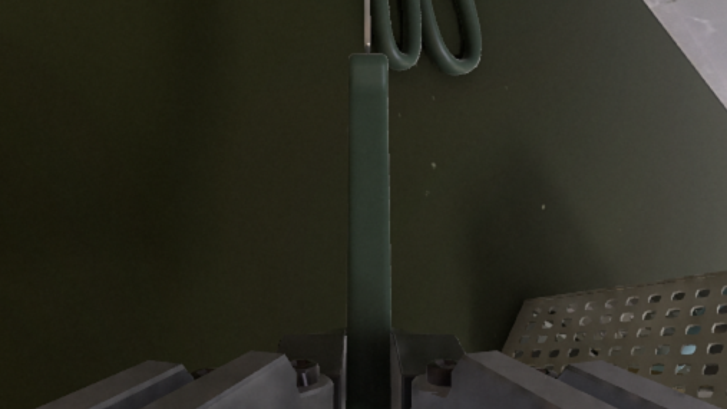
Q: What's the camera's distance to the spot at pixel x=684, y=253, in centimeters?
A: Approximately 48.6 cm
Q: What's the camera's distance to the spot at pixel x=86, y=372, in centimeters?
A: Approximately 20.5 cm
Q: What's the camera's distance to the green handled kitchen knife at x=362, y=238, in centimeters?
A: Approximately 15.6 cm
